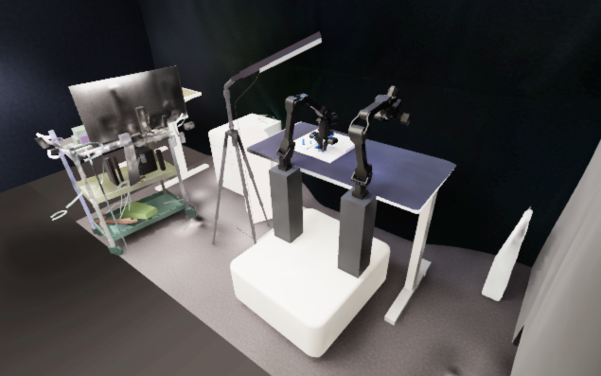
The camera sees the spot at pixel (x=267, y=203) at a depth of 2.84 metres.
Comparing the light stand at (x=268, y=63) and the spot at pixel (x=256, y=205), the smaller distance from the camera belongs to the light stand at (x=268, y=63).
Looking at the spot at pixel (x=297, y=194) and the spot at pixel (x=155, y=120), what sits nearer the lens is the spot at pixel (x=297, y=194).
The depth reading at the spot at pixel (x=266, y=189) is 2.77 metres.
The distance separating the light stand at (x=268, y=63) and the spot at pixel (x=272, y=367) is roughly 1.66 metres.
